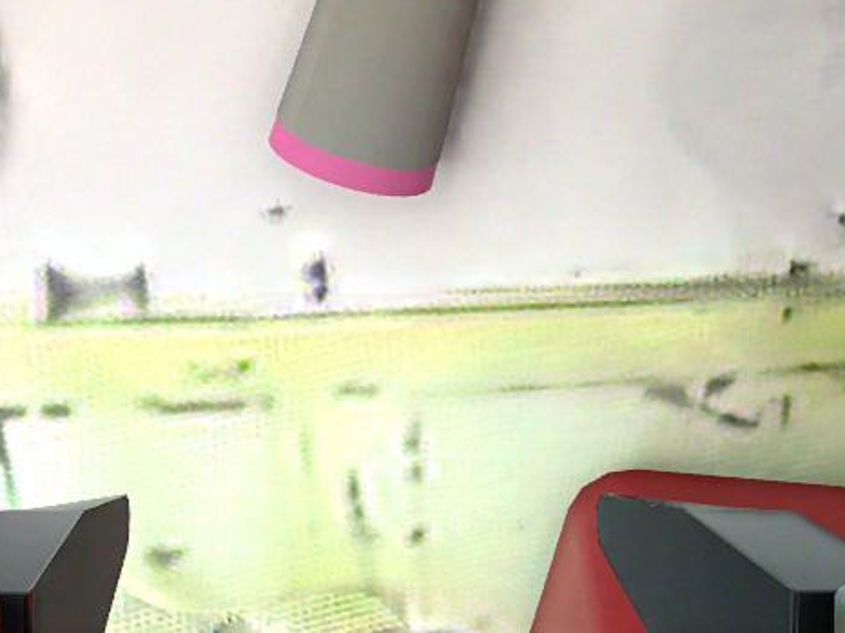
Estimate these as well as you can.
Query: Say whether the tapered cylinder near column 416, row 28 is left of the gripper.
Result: no
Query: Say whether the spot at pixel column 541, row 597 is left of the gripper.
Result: no
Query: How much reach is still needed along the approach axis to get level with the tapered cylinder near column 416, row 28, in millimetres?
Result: about 162 millimetres
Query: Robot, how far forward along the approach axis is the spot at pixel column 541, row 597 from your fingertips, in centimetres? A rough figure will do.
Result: about 27 centimetres
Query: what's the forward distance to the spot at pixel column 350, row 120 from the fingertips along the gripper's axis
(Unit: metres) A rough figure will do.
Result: about 0.17 metres
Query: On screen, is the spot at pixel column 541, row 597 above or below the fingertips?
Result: below
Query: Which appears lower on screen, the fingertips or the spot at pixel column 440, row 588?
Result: the spot at pixel column 440, row 588
